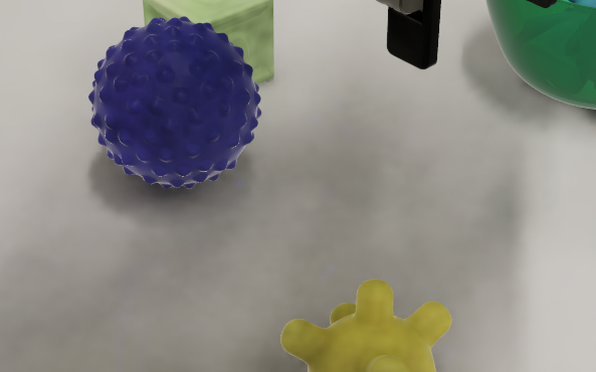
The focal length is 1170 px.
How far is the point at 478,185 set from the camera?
0.61 meters

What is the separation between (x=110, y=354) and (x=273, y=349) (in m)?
0.07

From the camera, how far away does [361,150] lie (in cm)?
63.5

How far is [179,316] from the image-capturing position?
531mm

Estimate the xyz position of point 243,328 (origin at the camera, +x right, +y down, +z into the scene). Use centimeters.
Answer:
(-2.4, 6.3, 52.5)

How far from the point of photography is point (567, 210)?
594 millimetres

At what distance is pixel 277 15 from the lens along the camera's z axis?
2.476 feet

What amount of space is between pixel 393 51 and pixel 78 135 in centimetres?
23.7

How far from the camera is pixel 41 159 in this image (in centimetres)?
62.7

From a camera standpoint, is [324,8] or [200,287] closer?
[200,287]

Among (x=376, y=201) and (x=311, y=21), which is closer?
(x=376, y=201)

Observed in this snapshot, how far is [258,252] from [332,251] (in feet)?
0.12

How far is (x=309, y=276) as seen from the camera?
55.2 centimetres

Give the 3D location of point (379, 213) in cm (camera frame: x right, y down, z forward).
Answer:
(4.1, 1.4, 59.1)

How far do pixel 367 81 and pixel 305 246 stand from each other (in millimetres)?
156

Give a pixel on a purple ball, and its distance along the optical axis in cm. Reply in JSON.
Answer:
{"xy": [186, 134], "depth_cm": 55.8}

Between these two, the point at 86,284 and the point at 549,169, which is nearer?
the point at 86,284

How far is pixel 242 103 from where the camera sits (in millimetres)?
572
